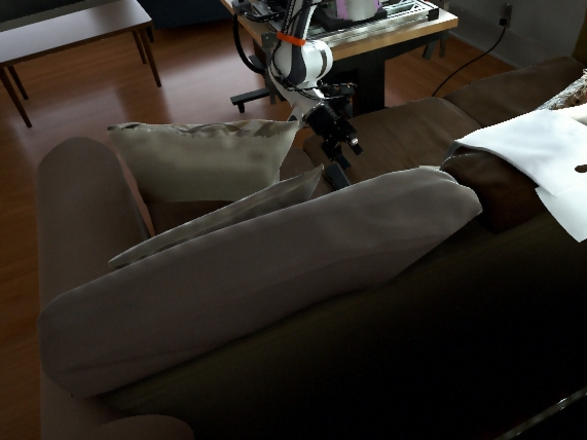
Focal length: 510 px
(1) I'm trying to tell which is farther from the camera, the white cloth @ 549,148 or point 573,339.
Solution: Point 573,339 sits farther back.
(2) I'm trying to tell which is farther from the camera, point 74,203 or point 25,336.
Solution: Point 25,336 sits farther back.
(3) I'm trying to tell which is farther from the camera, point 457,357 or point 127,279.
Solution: Point 457,357 sits farther back.
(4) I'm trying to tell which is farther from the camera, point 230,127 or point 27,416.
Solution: Point 27,416 sits farther back.
